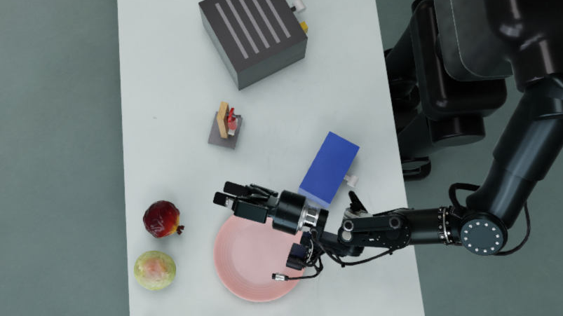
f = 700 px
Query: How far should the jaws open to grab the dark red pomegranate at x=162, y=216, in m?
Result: 0.07 m
